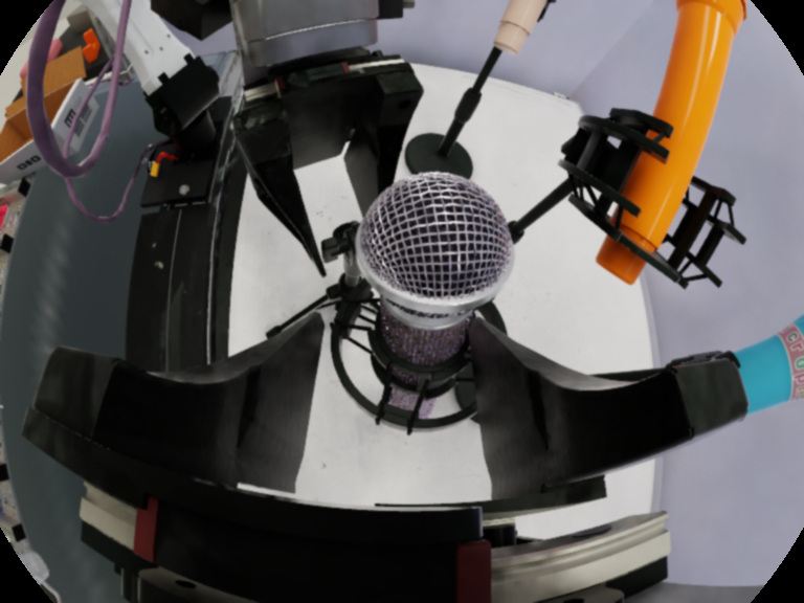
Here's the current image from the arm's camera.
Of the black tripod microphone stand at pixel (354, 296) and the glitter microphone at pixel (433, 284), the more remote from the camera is the black tripod microphone stand.
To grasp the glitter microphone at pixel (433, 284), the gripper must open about five centimetres.
